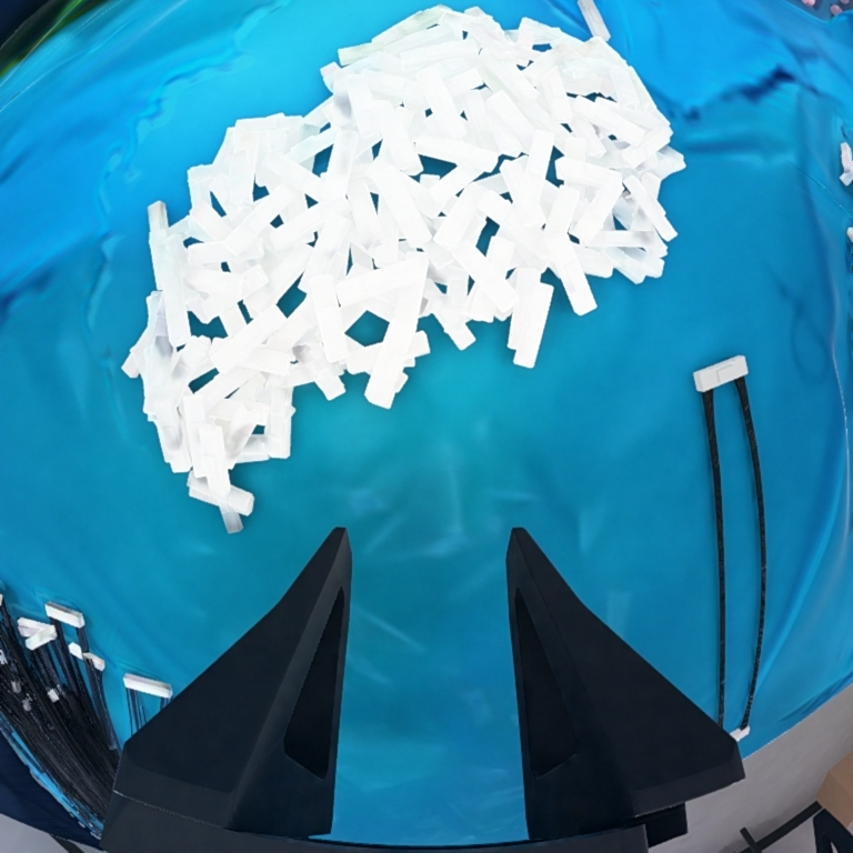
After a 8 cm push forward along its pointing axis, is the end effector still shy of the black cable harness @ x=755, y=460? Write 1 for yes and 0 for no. 0
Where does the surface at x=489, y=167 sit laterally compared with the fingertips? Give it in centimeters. The left/right displacement of the surface at x=489, y=167 relative to the tool tip is 2.1 cm right.
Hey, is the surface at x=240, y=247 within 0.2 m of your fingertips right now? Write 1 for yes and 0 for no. 1
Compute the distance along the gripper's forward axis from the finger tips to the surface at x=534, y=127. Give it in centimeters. In the pointing direction, the distance still to close between the jaws and the surface at x=534, y=127 is 11.1 cm.
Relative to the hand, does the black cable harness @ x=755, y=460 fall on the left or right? To bring the tool in line with the black cable harness @ x=755, y=460, nudge it right.
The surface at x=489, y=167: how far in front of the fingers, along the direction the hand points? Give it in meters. Depth-wise, along the approach, the surface at x=489, y=167 lies in front of the fingers by 0.089 m.
